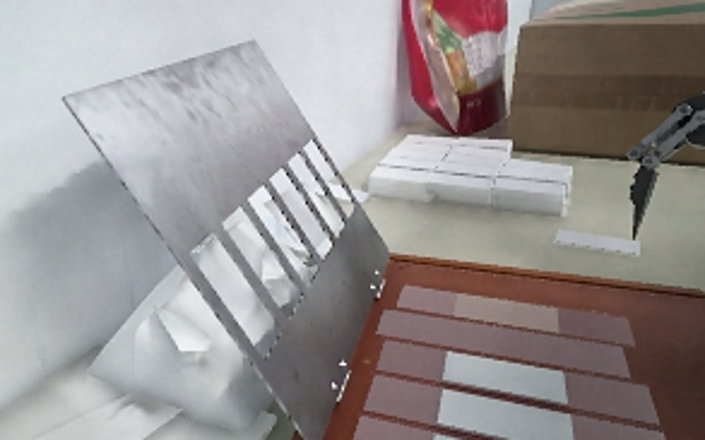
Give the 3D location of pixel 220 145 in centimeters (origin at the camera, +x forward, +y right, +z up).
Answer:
(39.2, -9.5, 5.1)

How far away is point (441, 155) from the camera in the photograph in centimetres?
86.8

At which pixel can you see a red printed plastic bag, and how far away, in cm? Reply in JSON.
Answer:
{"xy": [455, 85], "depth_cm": 108.1}

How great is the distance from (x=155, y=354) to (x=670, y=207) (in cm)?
65.9

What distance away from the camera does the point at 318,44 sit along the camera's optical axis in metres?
0.75

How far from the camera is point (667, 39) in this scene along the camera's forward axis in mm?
887

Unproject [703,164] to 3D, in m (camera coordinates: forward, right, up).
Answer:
(0.933, 0.470, 0.071)

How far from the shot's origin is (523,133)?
3.233ft

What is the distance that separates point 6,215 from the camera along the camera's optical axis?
339 mm

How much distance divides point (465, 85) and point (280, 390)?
86.8 cm

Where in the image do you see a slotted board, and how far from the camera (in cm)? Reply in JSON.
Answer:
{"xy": [237, 106], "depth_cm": 44.1}

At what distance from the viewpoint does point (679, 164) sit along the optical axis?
3.090ft

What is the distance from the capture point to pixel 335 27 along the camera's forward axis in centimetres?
79.0

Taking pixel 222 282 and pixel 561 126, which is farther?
pixel 561 126

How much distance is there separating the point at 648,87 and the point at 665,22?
3.26 inches

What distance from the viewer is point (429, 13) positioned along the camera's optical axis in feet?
3.50

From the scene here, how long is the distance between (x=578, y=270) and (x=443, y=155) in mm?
304
